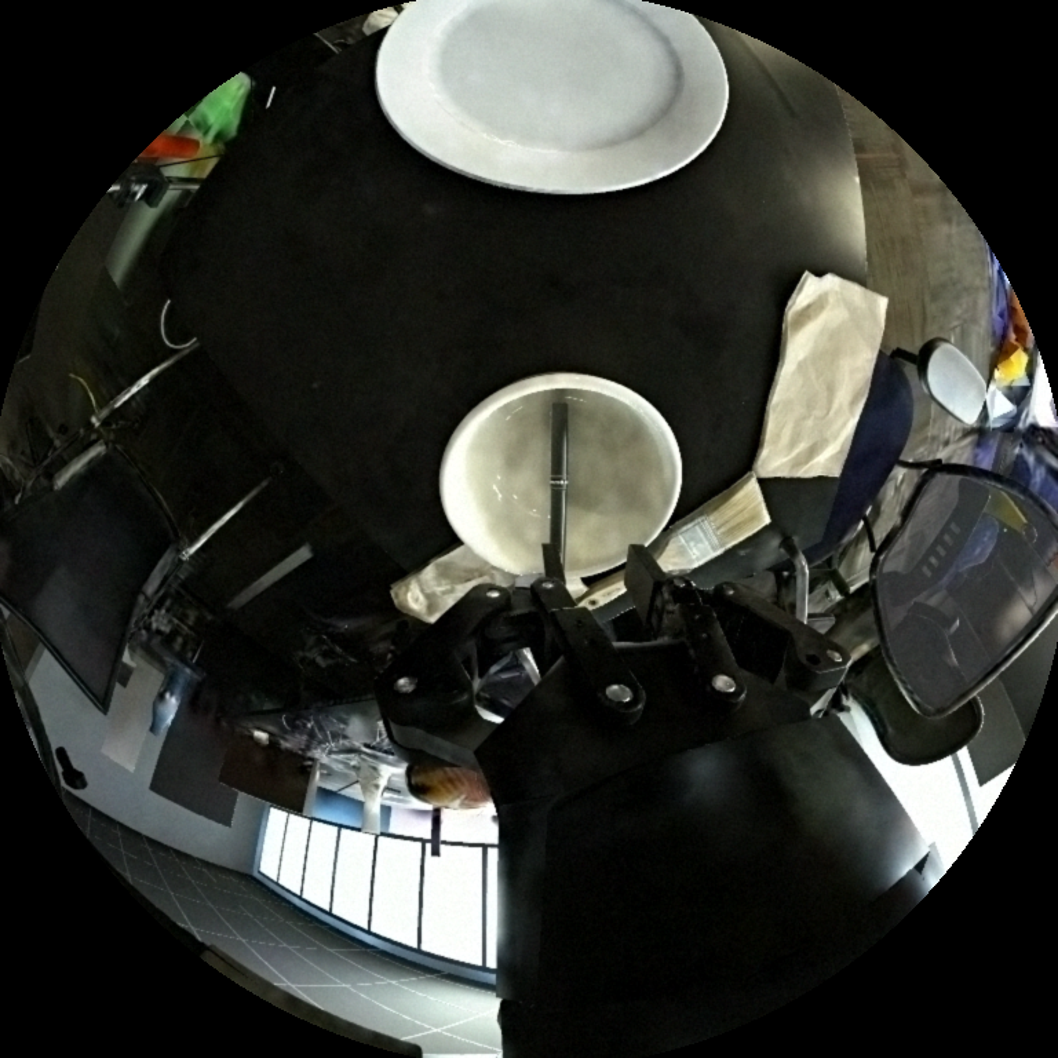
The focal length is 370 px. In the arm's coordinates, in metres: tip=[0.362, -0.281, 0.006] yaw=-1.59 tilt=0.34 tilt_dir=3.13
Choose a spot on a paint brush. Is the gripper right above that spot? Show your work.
Paint brush: at (748, 504)
Spot straight below the gripper: (570, 461)
Offset right in the picture ≈ 0.151 m
Offset up in the picture ≈ -0.026 m
Picture right, in the arm's axes = (cos(yaw), sin(yaw)) = (cos(-1.59), sin(-1.59)) = (-0.019, -1.000)
Picture up, in the arm's axes = (-sin(yaw), cos(yaw)) = (1.000, -0.019)
Move = offset right × picture right + offset up × picture up = 0.151 × (-0.019, -1.000) + (-0.026) × (1.000, -0.019) = (-0.029, -0.151) m
Goal = tip + move = (0.362, -0.281) + (-0.029, -0.151) = (0.333, -0.432) m
Length of the move = √((-0.029)² + (-0.151)²) = 0.154 m
Lined up (within 0.02 m)? 0.154 ≥ 0.02, so no
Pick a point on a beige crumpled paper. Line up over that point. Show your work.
Beige crumpled paper: at (809, 440)
Spot straight below the gripper: (570, 461)
Offset right in the picture ≈ 0.194 m
Offset up in the picture ≈ 0.035 m
Picture right, in the arm's axes = (cos(yaw), sin(yaw)) = (cos(-1.59), sin(-1.59)) = (-0.019, -1.000)
Picture up, in the arm's axes = (-sin(yaw), cos(yaw)) = (1.000, -0.019)
Move = offset right × picture right + offset up × picture up = 0.194 × (-0.019, -1.000) + 0.035 × (1.000, -0.019) = (0.031, -0.195) m
Goal = tip + move = (0.362, -0.281) + (0.031, -0.195) = (0.393, -0.476) m
Length of the move = √(0.031² + (-0.195)²) = 0.197 m
Lined up before moving (within 0.02 m)? 0.197 ≥ 0.02, so no
